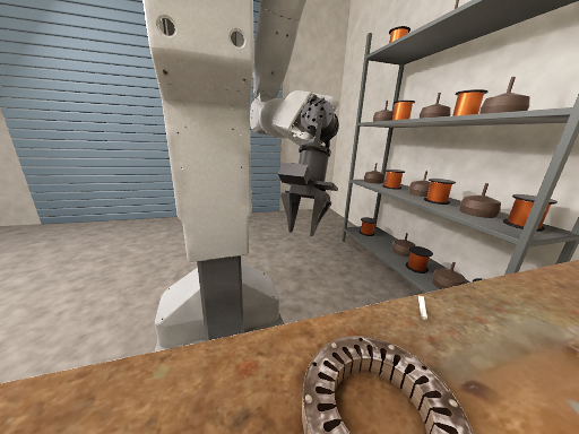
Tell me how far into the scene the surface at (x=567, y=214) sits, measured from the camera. 1.1 meters or so.
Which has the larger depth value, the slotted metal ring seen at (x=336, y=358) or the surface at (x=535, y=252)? The surface at (x=535, y=252) is further.
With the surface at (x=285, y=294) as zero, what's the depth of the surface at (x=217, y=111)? Close to -1.0 meters.
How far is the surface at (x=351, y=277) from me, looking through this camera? About 1.8 meters from the camera.
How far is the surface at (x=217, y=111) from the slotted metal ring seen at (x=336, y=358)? The distance is about 0.5 meters.
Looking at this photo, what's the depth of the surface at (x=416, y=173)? Close to 1.9 meters.
